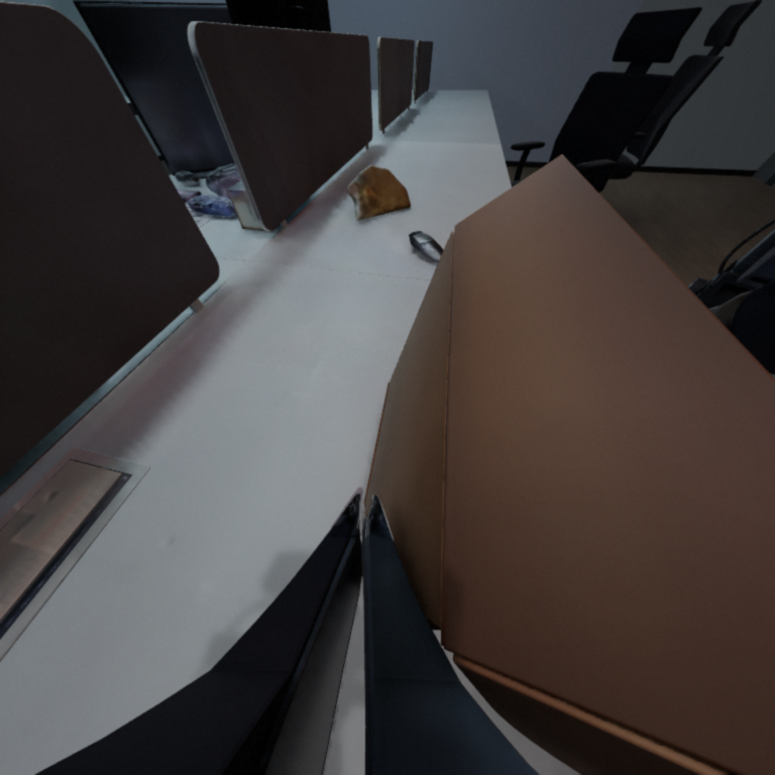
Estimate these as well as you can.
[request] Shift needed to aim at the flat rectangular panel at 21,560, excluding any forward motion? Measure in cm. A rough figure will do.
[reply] 39 to the left; 18 down
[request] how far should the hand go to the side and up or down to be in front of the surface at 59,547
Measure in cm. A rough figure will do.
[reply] 36 to the left; 17 down
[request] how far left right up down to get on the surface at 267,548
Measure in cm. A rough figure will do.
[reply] 13 to the left; 17 down
